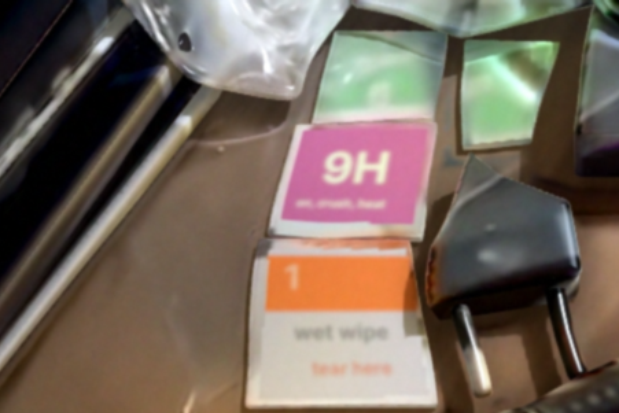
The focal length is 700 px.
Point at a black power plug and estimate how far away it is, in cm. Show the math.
Location: (498, 250)
Edges: (425, 279), (581, 268)
Size in the image = sqrt((581 - 425)**2 + (279 - 268)**2) = 156 px
True size ~ 2.9 cm
Distance = focal length * true size / size in the image = 700 * 2.9 / 156 = 13.0 cm
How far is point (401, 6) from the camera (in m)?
0.17
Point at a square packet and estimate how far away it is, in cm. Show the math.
Location: (338, 329)
Edges: (248, 323), (424, 323)
Size in the image = 424 - 248 = 176 px
True size ~ 4.0 cm
Distance = focal length * true size / size in the image = 700 * 4.0 / 176 = 15.9 cm
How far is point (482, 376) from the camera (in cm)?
13.2
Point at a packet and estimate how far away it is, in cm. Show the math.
Location: (364, 59)
Edges: (322, 77), (441, 79)
Size in the image = sqrt((441 - 322)**2 + (79 - 77)**2) = 119 px
True size ~ 3.2 cm
Distance = focal length * true size / size in the image = 700 * 3.2 / 119 = 18.8 cm
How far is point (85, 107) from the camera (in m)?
0.18
